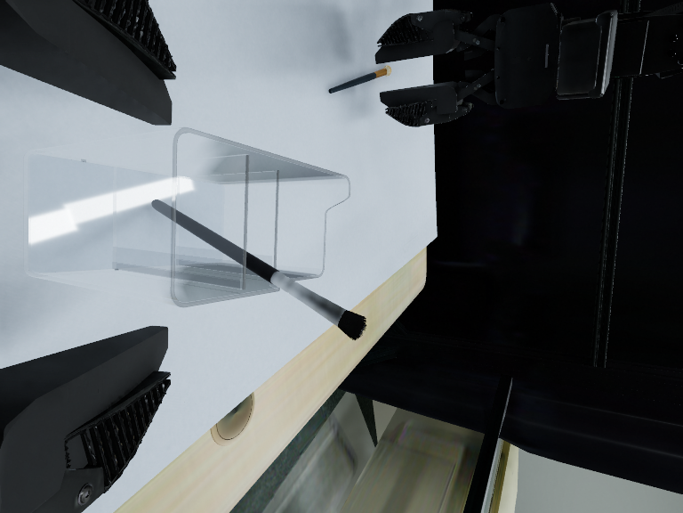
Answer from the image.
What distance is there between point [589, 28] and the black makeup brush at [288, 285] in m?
roughly 0.24 m
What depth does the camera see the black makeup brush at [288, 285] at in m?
roughly 0.19 m
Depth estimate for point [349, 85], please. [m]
roughly 0.44 m
